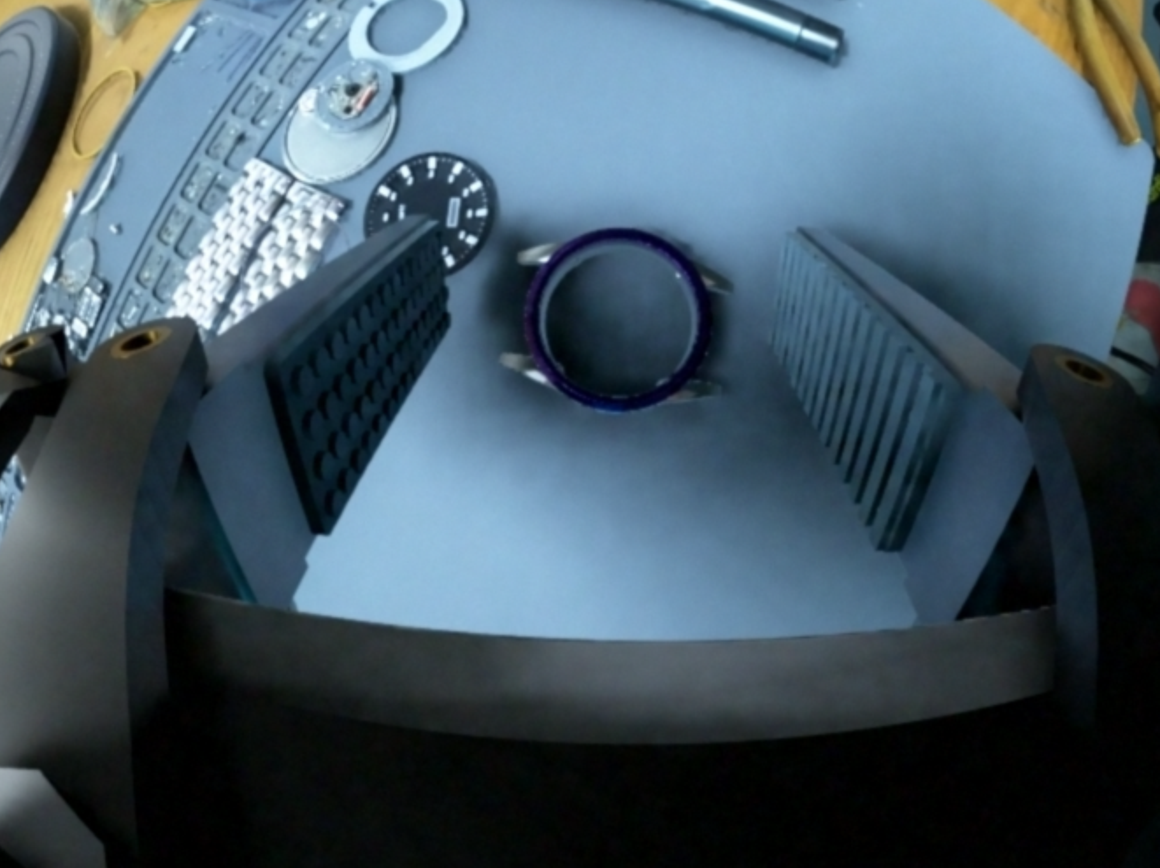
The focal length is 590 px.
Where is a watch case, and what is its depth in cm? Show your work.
Location: (699, 279)
Edges: (525, 308), (712, 332)
Span in pixels = sqrt((712 - 525)^2 + (332 - 308)^2) = 189 px
Physical span: about 3.8 cm
Distance from the camera = focal length * physical span / span in pixels = 590 * 3.8 / 189 = 11.9 cm
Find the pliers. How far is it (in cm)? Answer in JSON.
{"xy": [1124, 127], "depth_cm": 12.4}
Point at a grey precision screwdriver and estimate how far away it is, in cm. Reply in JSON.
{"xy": [713, 6], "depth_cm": 12.2}
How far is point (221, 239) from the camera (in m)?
0.127
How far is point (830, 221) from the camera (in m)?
0.130
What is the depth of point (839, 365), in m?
0.075
